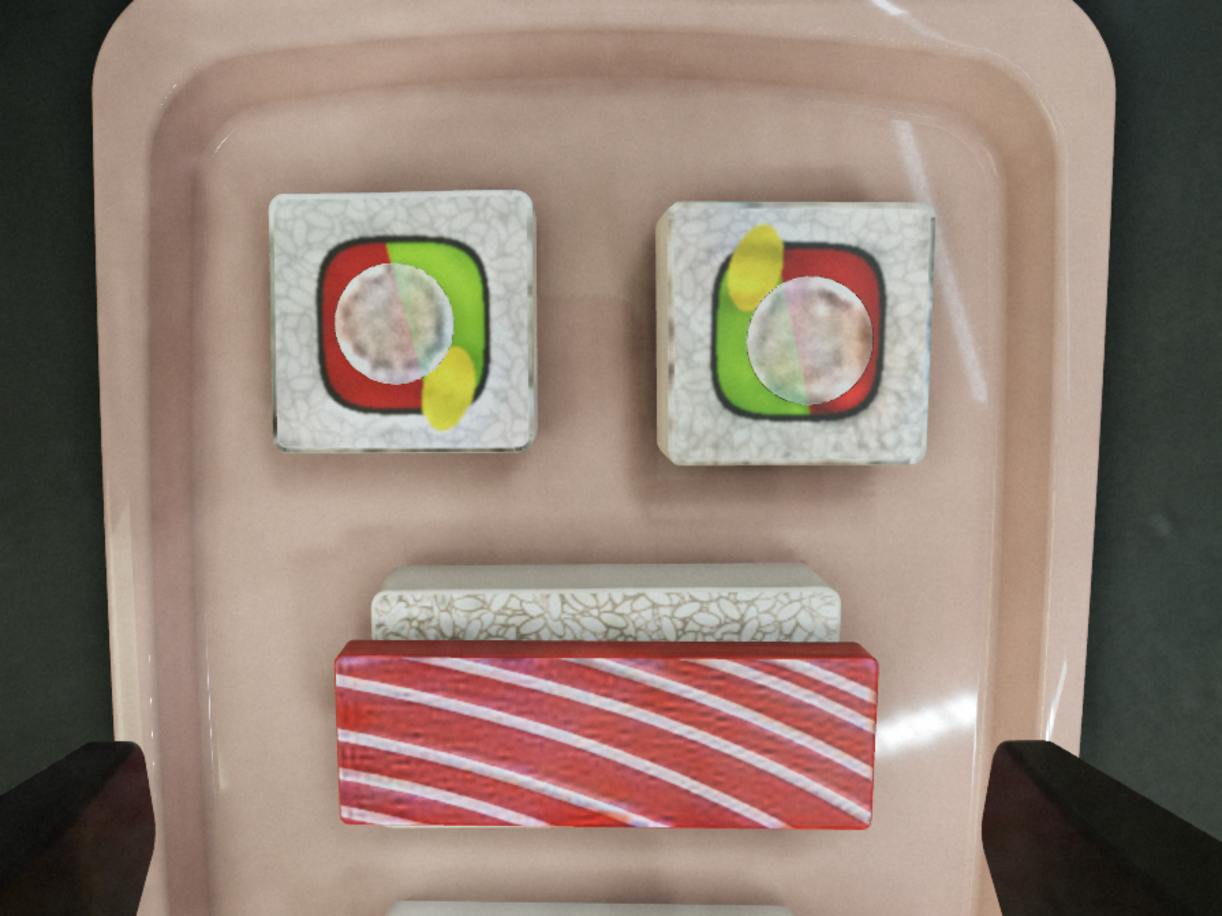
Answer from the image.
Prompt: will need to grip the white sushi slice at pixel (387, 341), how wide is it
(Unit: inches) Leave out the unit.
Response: 1.5

